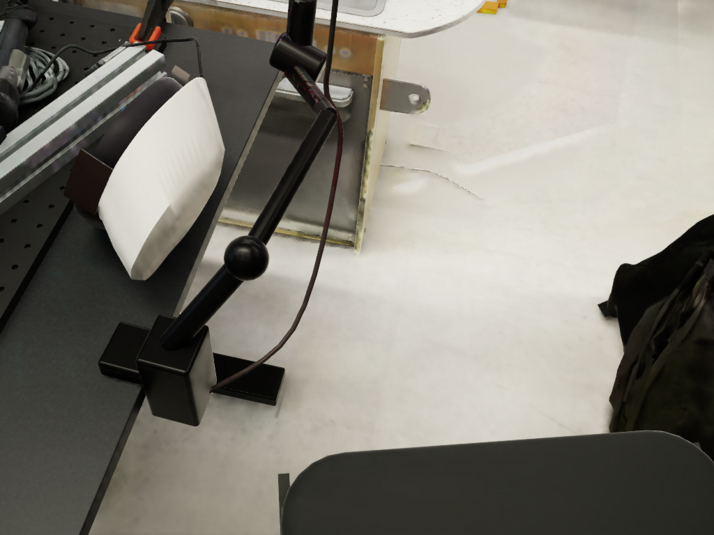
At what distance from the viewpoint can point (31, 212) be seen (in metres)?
0.73

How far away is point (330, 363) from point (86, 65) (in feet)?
2.56

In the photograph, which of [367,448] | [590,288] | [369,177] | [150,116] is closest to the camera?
[150,116]

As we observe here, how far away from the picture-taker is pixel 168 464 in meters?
1.33

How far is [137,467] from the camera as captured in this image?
1.33m

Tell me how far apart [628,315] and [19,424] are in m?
1.20

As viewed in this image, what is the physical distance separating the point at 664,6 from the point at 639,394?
1528 mm

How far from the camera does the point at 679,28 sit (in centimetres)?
224.5

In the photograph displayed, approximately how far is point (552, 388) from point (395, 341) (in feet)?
1.04

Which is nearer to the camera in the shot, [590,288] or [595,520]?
[595,520]

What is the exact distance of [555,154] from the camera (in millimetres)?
1882

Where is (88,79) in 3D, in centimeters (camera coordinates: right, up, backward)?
(-27.8, 19.5, -79.4)

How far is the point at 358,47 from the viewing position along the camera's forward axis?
4.071 ft

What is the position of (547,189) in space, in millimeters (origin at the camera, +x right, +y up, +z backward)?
(446, 183, -1805)

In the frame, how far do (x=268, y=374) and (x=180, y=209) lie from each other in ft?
2.73

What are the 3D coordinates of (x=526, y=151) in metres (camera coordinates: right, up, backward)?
(0.414, 0.284, -1.881)

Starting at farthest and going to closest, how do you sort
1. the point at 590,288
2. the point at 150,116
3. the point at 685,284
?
the point at 590,288, the point at 685,284, the point at 150,116

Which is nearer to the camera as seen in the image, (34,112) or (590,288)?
(34,112)

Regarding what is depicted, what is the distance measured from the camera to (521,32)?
218.0cm

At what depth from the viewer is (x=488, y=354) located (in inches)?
59.73

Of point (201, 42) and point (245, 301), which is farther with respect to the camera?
point (245, 301)

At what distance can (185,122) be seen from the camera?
0.63 metres

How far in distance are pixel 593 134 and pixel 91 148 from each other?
4.779 ft
